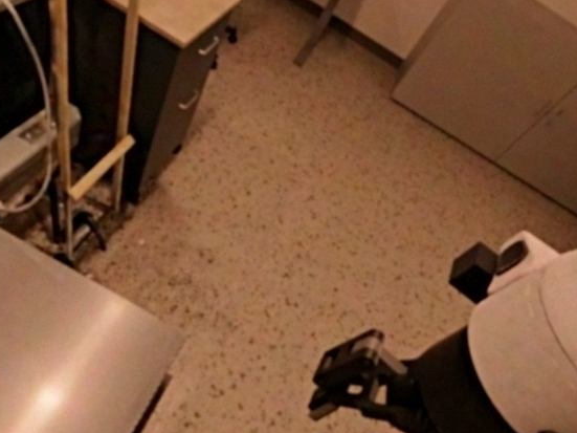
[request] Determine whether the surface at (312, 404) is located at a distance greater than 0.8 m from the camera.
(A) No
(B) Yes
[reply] A
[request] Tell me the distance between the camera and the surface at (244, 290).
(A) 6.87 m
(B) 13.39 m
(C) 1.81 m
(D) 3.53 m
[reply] C
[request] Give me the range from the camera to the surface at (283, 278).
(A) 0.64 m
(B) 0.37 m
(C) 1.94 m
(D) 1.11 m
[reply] C
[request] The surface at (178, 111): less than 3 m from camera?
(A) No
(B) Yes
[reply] B
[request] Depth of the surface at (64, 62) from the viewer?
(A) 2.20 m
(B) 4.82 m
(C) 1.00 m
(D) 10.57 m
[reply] C
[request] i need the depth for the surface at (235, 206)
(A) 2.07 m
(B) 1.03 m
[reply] A
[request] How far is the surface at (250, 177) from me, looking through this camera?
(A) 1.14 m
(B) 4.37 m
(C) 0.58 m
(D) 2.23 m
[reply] D
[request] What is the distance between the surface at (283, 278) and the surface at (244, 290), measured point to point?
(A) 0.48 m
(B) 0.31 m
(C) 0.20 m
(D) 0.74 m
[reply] C
